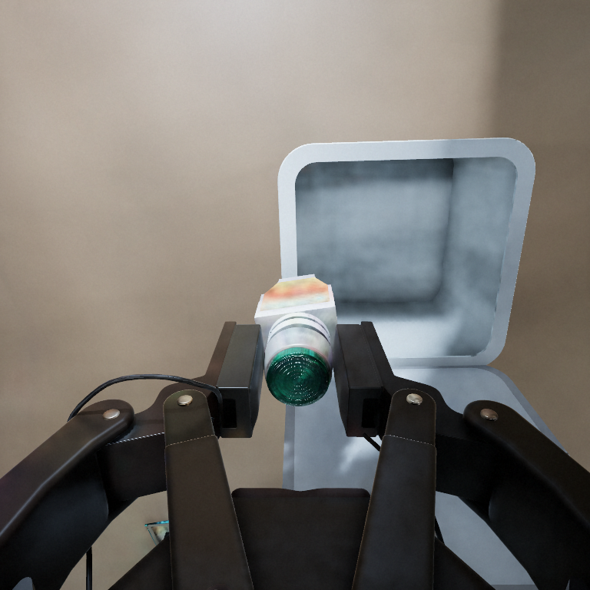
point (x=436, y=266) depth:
36.5 centimetres
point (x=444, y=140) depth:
22.2 centimetres
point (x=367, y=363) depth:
13.5 centimetres
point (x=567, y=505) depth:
7.9 centimetres
